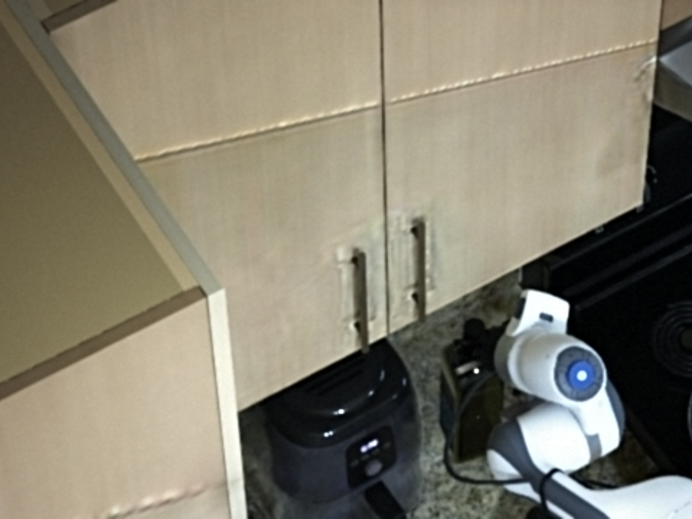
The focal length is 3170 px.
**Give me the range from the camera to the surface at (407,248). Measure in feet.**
13.3 feet.

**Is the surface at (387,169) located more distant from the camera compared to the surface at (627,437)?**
Nope.

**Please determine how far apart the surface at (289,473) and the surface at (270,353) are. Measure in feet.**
1.5 feet.

